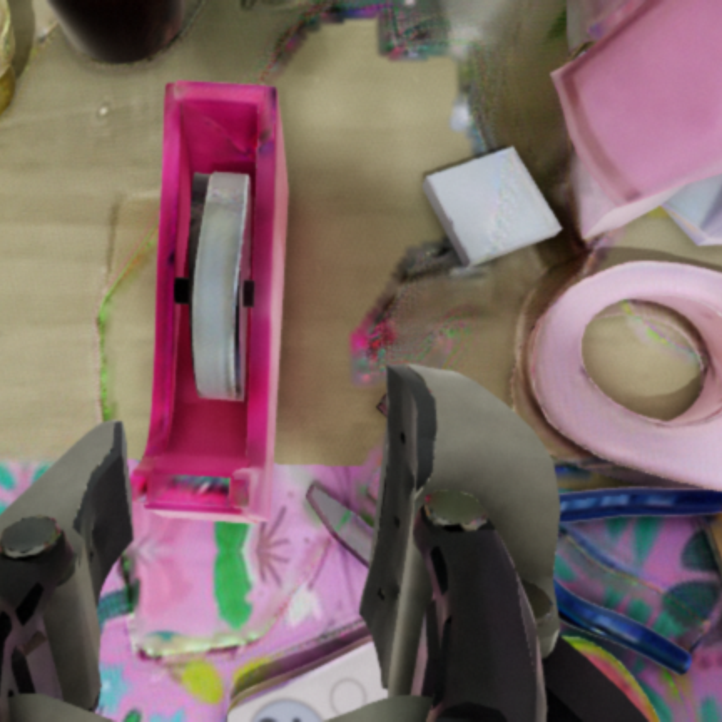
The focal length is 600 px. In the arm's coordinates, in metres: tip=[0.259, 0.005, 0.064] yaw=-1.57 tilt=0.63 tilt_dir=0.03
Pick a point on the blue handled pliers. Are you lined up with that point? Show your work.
Blue handled pliers: at (607, 500)
Spot straight below the gripper: (273, 460)
Offset right in the picture ≈ 0.150 m
Offset up in the picture ≈ -0.018 m
Picture right, in the arm's axes = (cos(yaw), sin(yaw)) = (cos(-1.57), sin(-1.57)) = (0.001, -1.000)
Picture up, in the arm's axes = (-sin(yaw), cos(yaw)) = (1.000, 0.001)
Move = offset right · picture right + offset up · picture up = 0.150 · (0.001, -1.000) + (-0.018) · (1.000, 0.001) = (-0.018, -0.150) m
Target = tip + move = (0.259, 0.005) + (-0.018, -0.150) = (0.241, -0.145) m
Length of the move = √((-0.018)² + (-0.150)²) = 0.151 m
Lined up (within 0.02 m)? 0.151 ≥ 0.02, so no
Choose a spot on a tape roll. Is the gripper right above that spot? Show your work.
Tape roll: at (216, 236)
Spot straight below the gripper: (273, 460)
Offset right in the picture ≈ -0.015 m
Offset up in the picture ≈ 0.068 m
Picture right, in the arm's axes = (cos(yaw), sin(yaw)) = (cos(-1.57), sin(-1.57)) = (0.001, -1.000)
Picture up, in the arm's axes = (-sin(yaw), cos(yaw)) = (1.000, 0.001)
Move = offset right · picture right + offset up · picture up = -0.015 · (0.001, -1.000) + 0.068 · (1.000, 0.001) = (0.068, 0.015) m
Target = tip + move = (0.259, 0.005) + (0.068, 0.015) = (0.327, 0.020) m
Length of the move = √(0.068² + 0.015²) = 0.070 m
Lined up (within 0.02 m)? 0.070 ≥ 0.02, so no
